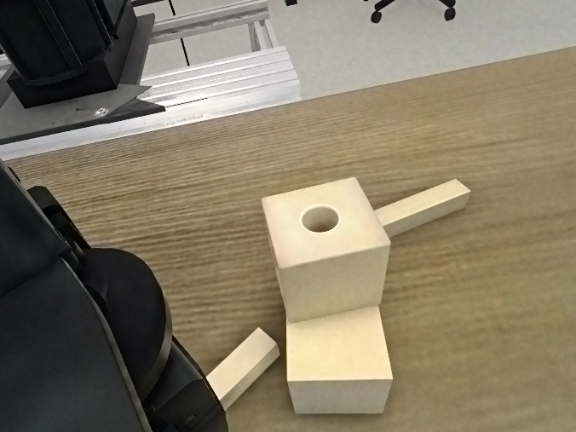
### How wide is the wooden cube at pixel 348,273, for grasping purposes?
3.0 centimeters wide.

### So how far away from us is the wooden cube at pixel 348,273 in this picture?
I'd estimate 10.2 centimeters.

